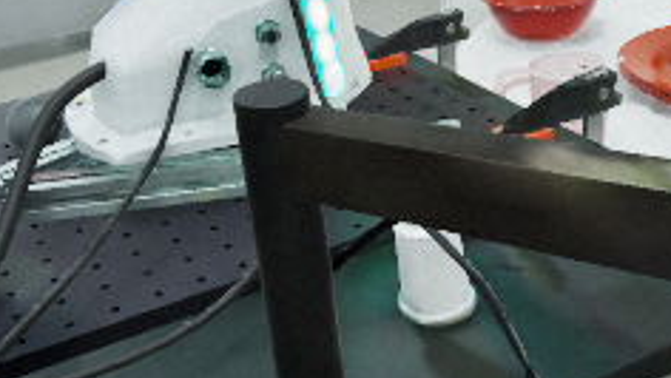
How far is the red bowl at (x=533, y=18) beyond the point at (x=140, y=58) as seen from the camera?
Options: 0.40 m | 0.86 m | 0.59 m
-> 0.59 m
What's the depth of the point at (x=112, y=348) in this frame?
Options: 0.48 m | 0.97 m
-> 0.48 m
How far is the point at (x=564, y=353) away from the red bowl at (x=533, y=18)?
Options: 0.53 m | 0.76 m
-> 0.76 m
Can you tell how far the point at (x=58, y=274) is from the camera?
Options: 1.61 m | 0.92 m | 0.30 m | 0.52 m
-> 0.52 m
